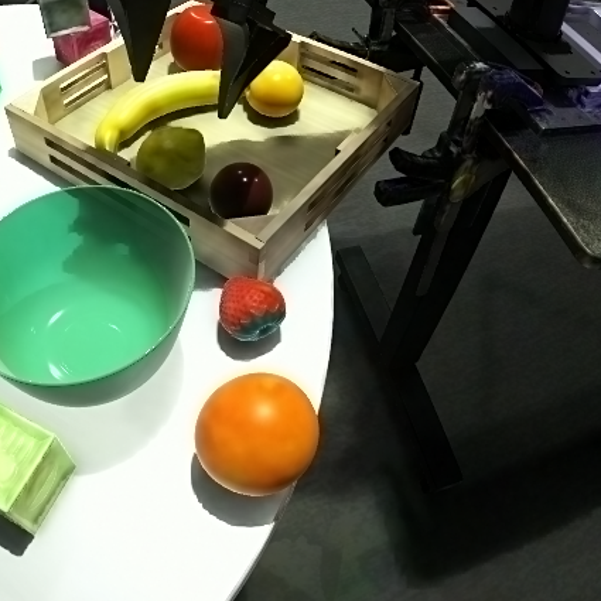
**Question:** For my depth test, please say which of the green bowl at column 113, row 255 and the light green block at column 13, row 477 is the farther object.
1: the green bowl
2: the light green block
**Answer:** 1: the green bowl

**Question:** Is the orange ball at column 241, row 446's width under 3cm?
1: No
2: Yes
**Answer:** 1: No

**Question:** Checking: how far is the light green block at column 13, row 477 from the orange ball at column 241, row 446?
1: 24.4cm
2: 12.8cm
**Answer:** 2: 12.8cm

